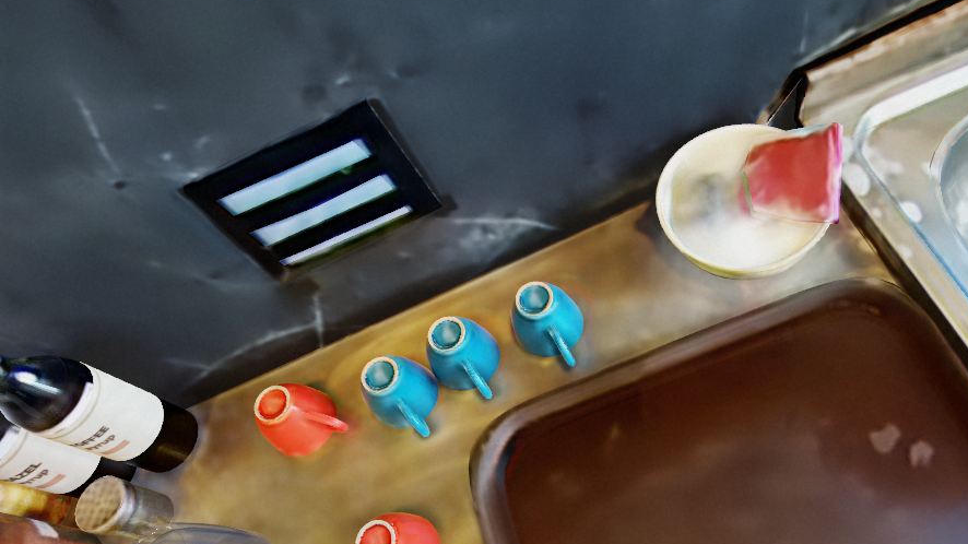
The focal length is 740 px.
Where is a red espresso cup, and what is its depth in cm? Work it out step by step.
Position in the image: (298, 434)
Endpoints: (264, 436), (328, 395)
Apparent size = √((328 − 264)² + (436 − 395)²) = 76 px
Actual size ≈ 6.6 cm
Distance from the camera = focal length × actual size / apparent size = 740 × 6.6 / 76 = 64.3 cm
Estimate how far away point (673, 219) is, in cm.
68.3
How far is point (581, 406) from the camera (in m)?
0.645
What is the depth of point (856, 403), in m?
0.603
